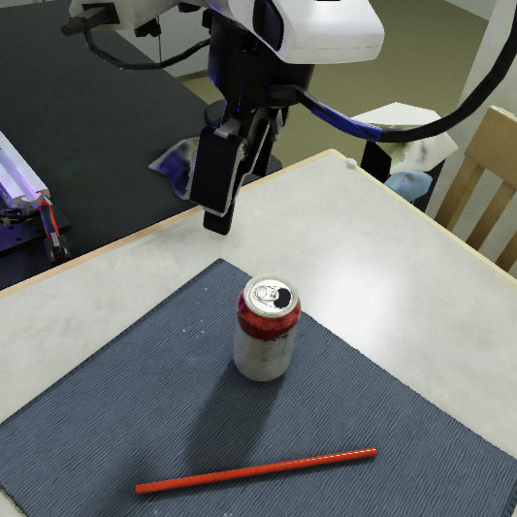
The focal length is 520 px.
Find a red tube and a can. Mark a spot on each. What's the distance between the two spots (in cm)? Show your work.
Red tube: at (199, 478), depth ~ 47.2 cm
Can: at (278, 306), depth ~ 49.1 cm
Offset in the image plane ~ 17.0 cm
Depth offset = 49.1 - 47.2 = 1.9 cm
Straight-line distance = sqrt(offset in the image plane**2 + depth offset**2) = sqrt(17.0**2 + 1.9**2) = 17.1 cm
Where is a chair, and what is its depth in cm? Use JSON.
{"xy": [506, 141], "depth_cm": 80.0}
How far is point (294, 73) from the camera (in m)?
0.343
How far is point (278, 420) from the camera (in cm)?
53.2
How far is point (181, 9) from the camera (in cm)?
38.6
